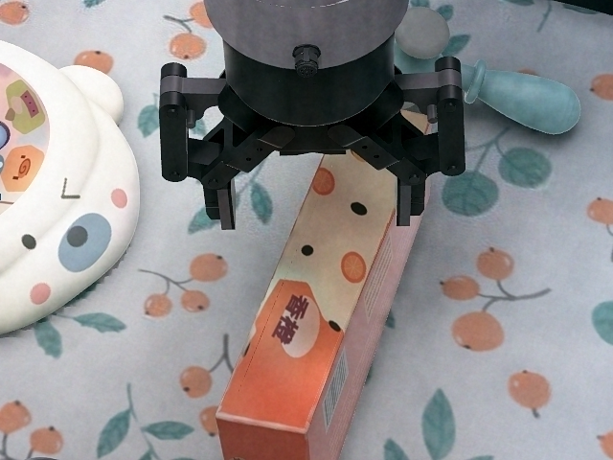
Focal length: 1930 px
Estimate the distance between the camera and the teal toy hammer at x=558, y=115. Use inches.
=> 45.7 inches
Please compute the straight-line distance between the teal toy hammer at x=558, y=115 and the point at x=515, y=145. Use inches.
=> 1.4 inches
Tell me how far it is between the point at x=520, y=386 and the point at x=1, y=303. Use inches.
=> 11.7 inches
So how far away from us is the point at x=1, y=303 in this picture? Use inches.
=> 43.1 inches
Along the viewing direction, how far away is the point at x=141, y=257? Use inches.
=> 44.9 inches
camera to the point at x=331, y=352 distance pls
Use inches.
=> 39.5 inches
Please give distance of the point at x=240, y=249 from the point at x=66, y=191. Use inches.
=> 4.3 inches
I want to know how far the point at x=240, y=249 is from the camera. Use inches.
=> 45.0 inches
